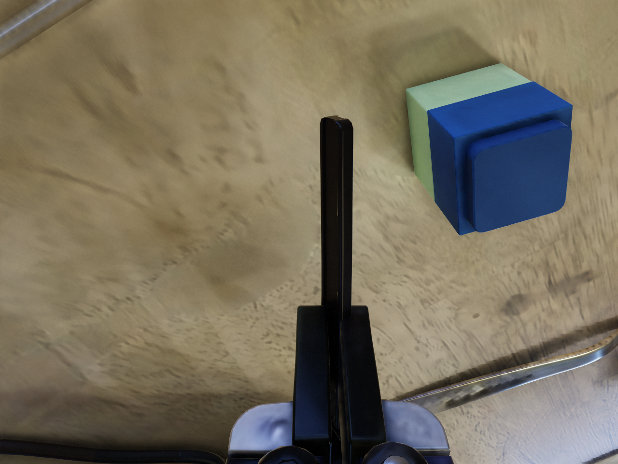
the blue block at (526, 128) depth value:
5.3 inches
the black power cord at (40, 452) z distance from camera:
8.6 inches
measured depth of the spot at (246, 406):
9.3 inches
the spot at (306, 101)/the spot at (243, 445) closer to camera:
the spot at (243, 445)
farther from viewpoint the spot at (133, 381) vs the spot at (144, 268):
the spot at (133, 381)
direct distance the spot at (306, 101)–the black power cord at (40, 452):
7.1 inches
